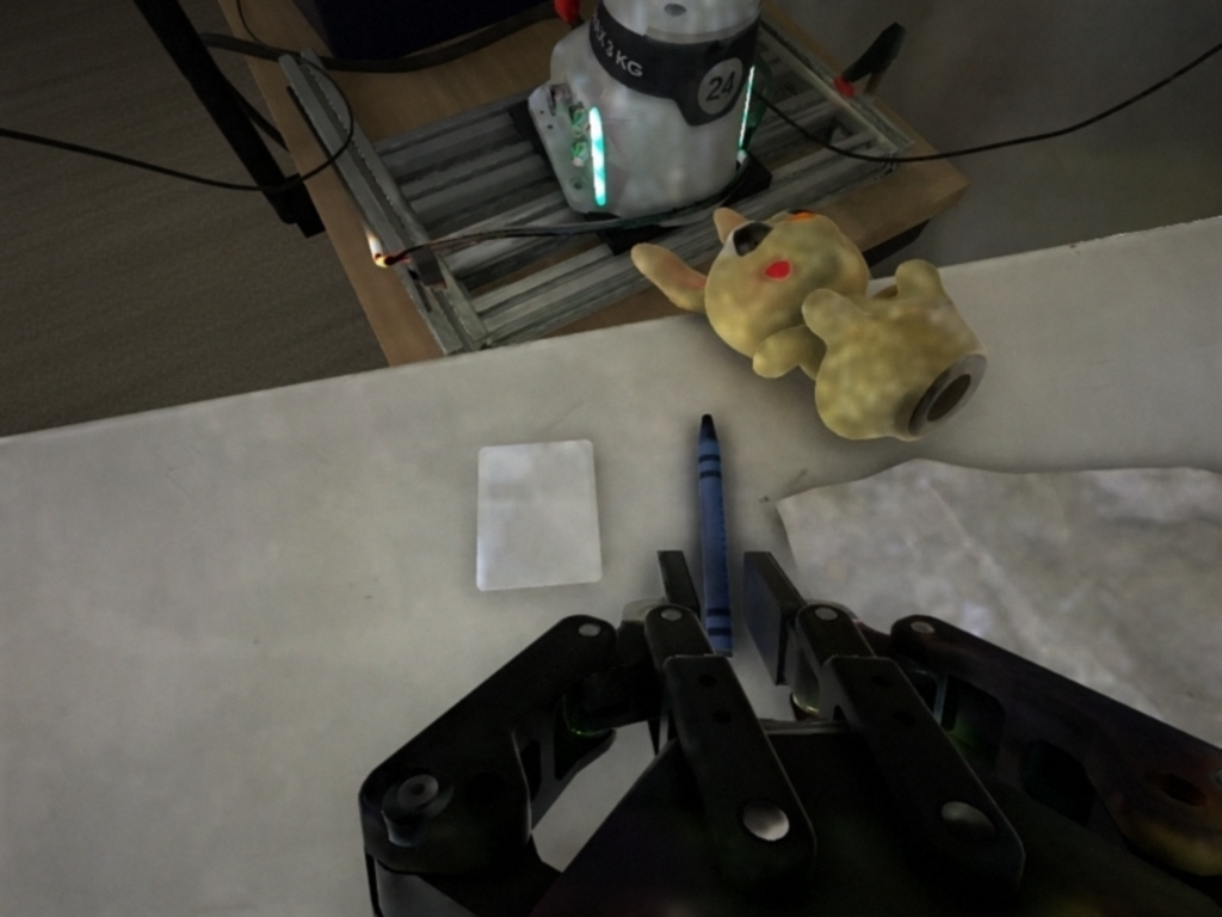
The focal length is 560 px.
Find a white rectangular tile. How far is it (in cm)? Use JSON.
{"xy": [539, 491], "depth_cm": 19.4}
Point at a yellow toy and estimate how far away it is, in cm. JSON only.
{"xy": [784, 260], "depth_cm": 18.3}
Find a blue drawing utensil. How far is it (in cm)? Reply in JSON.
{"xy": [721, 639], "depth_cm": 16.9}
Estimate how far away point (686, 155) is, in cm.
43.9
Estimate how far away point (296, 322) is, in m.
1.517
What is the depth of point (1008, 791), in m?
0.081
